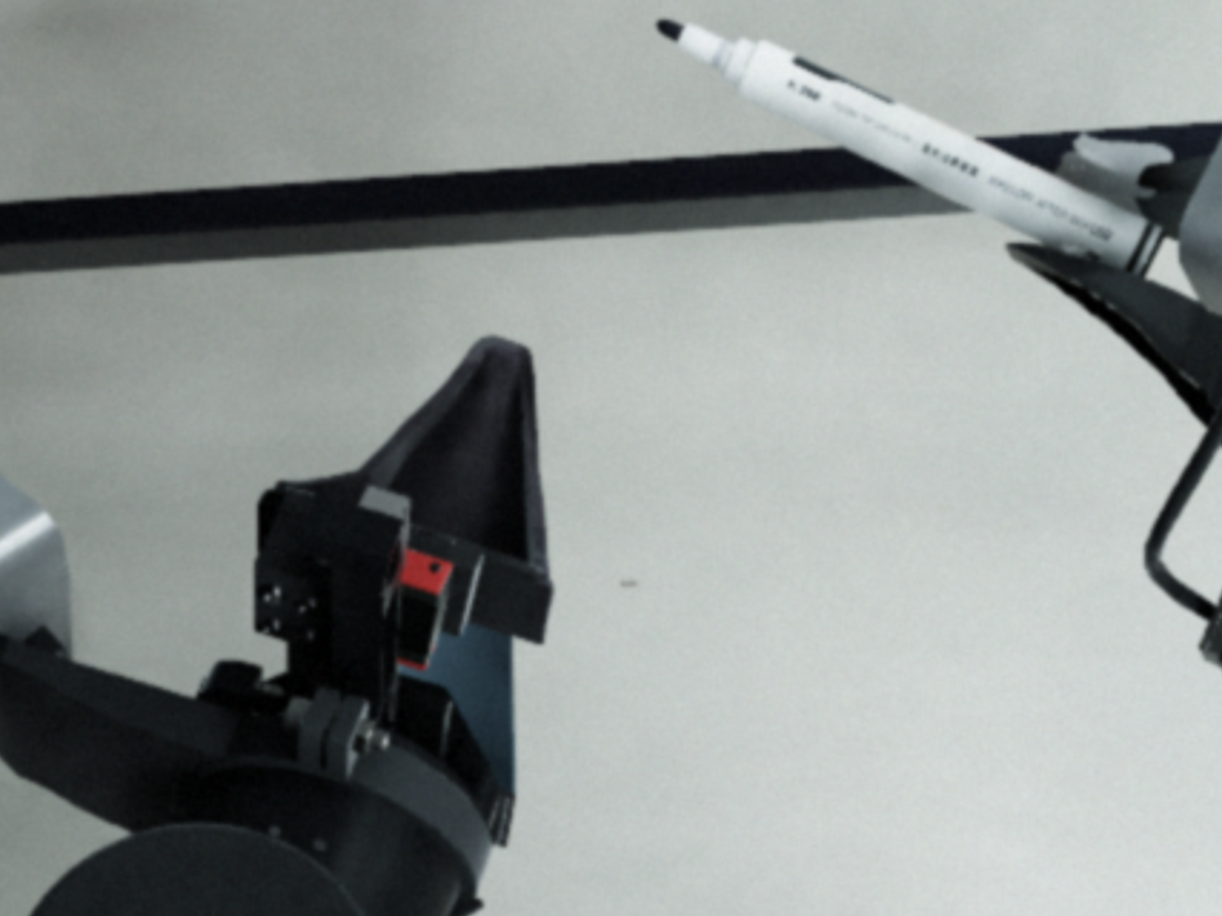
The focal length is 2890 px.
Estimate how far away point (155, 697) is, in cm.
57.6
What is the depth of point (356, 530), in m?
0.534
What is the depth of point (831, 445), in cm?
153.2
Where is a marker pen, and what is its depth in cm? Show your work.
Pixel: (819, 113)
Opposite edges: (655, 23), (1152, 259)
Span in the image = sqrt((1152 - 655)^2 + (259 - 23)^2) = 550 px
Physical span: about 13.0 cm
Depth = focal length * physical span / span in the image = 2890 * 13.0 / 550 = 68.3 cm
